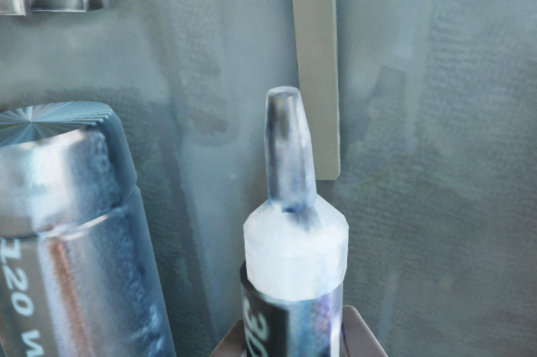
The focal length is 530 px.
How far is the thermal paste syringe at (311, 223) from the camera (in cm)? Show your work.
Actual size ~ 1.7 cm
Edges: (246, 220), (348, 225)
Size in the image = sqrt((348 - 246)**2 + (225 - 220)**2) = 102 px
Distance = focal length * actual size / size in the image = 530 * 1.7 / 102 = 8.8 cm
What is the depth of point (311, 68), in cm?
12.9
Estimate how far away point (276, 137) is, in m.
0.078
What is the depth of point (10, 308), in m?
0.126
